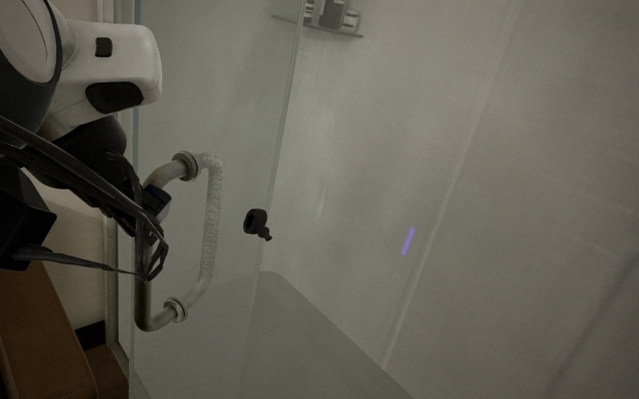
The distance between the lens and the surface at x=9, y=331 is 760mm.
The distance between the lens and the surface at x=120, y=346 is 1630mm.
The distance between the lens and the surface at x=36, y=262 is 925mm.
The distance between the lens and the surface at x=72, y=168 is 160mm.
